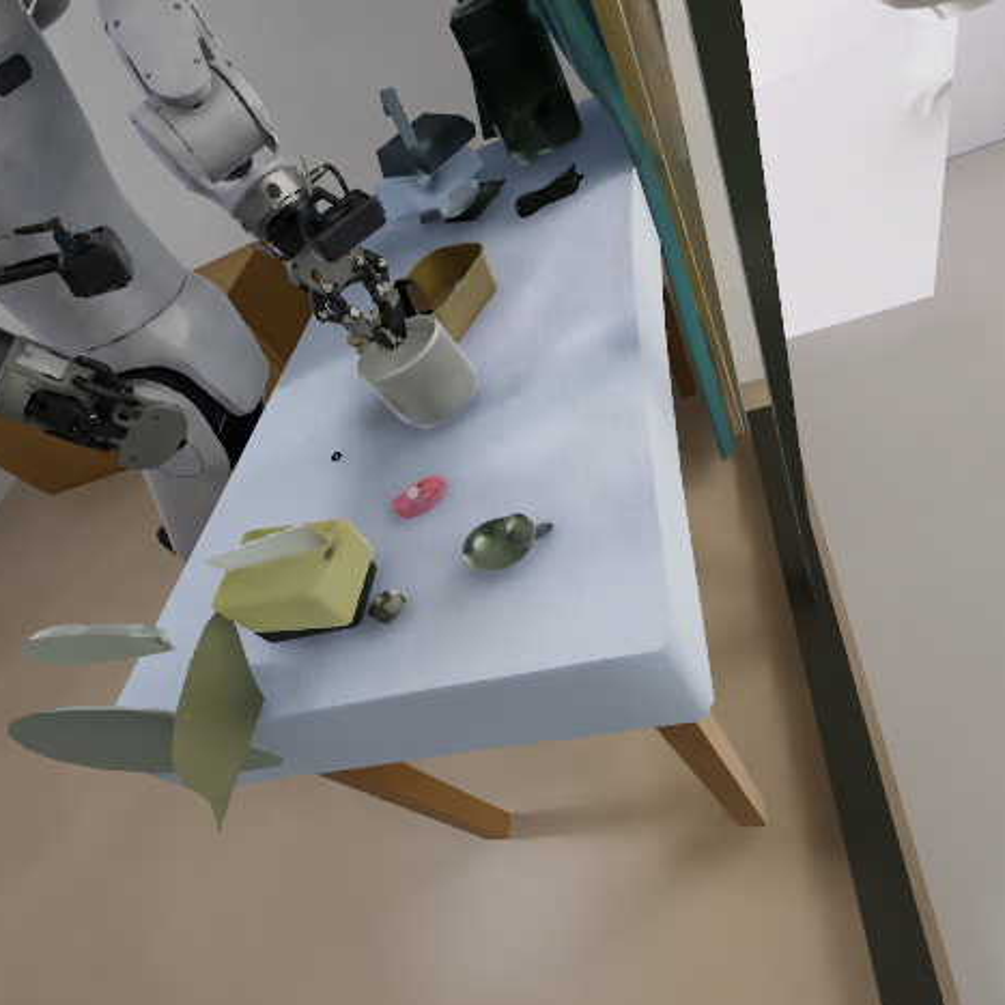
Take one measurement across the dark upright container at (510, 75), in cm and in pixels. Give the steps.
True size ~ 13.8 cm
Edge pixels: (478, 90), (556, 56)
Size in pixels = sqrt((556 - 478)**2 + (90 - 56)**2) = 85 px
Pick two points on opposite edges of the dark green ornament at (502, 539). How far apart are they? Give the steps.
True size ~ 6.7 cm
Edge pixels: (472, 568), (528, 516)
Size in pixels = sqrt((528 - 472)**2 + (568 - 516)**2) = 76 px
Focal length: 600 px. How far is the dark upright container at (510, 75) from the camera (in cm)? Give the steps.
Distance from the camera = focal length * true size / size in pixels = 600 * 13.8 / 85 = 97.4 cm
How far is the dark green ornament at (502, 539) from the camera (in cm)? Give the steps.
Distance from the camera = focal length * true size / size in pixels = 600 * 6.7 / 76 = 52.9 cm
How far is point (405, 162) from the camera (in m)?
1.105
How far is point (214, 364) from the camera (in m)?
0.895
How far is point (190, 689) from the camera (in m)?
0.483
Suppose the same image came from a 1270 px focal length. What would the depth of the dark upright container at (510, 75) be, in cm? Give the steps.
Distance from the camera = focal length * true size / size in pixels = 1270 * 13.8 / 85 = 206.2 cm
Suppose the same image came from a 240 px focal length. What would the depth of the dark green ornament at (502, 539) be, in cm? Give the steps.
Distance from the camera = focal length * true size / size in pixels = 240 * 6.7 / 76 = 21.2 cm
